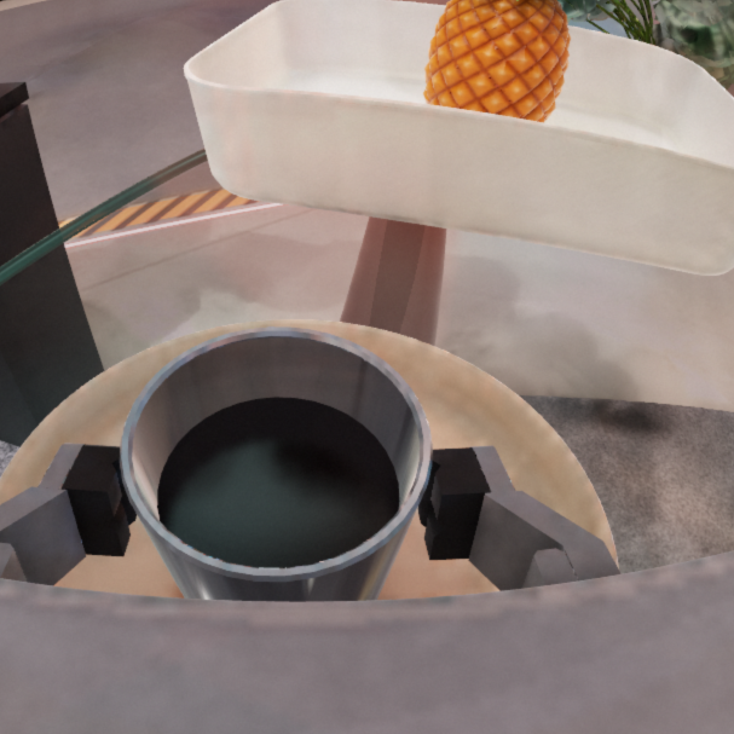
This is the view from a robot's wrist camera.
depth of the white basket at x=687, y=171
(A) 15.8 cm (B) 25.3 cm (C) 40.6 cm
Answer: B
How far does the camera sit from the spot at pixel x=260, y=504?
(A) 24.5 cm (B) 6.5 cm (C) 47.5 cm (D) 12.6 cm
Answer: D
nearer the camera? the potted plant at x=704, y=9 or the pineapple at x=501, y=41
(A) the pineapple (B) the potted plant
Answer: A
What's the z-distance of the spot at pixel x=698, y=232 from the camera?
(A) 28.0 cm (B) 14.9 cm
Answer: A
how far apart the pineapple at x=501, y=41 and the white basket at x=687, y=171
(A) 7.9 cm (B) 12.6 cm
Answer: B
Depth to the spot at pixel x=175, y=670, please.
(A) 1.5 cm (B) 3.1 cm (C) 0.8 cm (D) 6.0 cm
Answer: D
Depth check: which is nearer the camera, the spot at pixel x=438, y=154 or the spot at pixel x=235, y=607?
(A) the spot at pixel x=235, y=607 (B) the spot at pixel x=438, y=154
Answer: A
